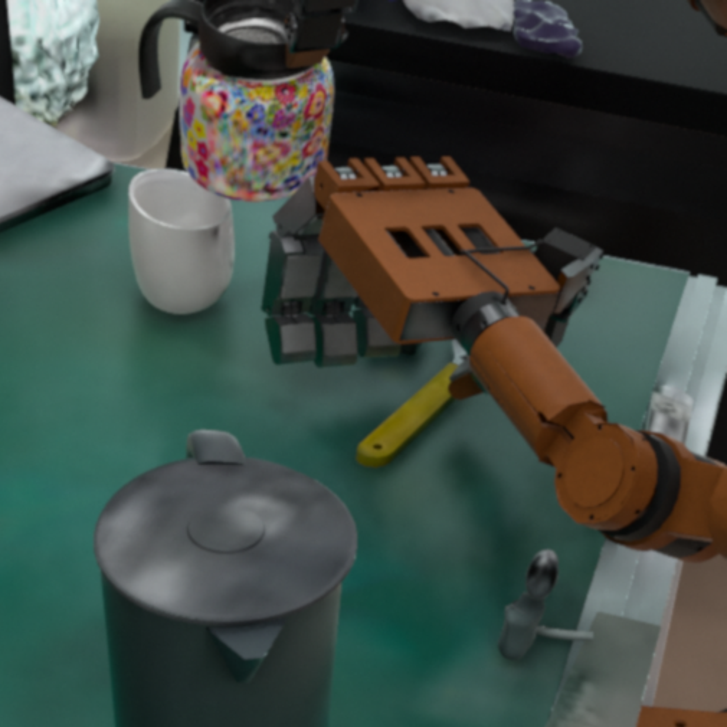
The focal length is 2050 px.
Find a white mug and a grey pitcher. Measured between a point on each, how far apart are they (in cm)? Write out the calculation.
White mug: pixel (187, 261), depth ≈ 155.4 cm
Grey pitcher: pixel (228, 691), depth ≈ 106.2 cm
Offset in the image plane ≈ 27.4 cm
Depth offset = 155.4 − 106.2 = 49.2 cm
Straight-line distance = √(offset in the image plane² + depth offset²) = √(27.4² + 49.2²) = 56.3 cm
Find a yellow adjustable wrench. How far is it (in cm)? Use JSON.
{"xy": [411, 428], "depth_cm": 147.6}
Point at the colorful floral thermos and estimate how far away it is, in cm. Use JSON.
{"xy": [248, 160], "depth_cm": 148.4}
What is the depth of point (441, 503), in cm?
142.0
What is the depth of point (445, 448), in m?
1.474
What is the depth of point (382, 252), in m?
1.323
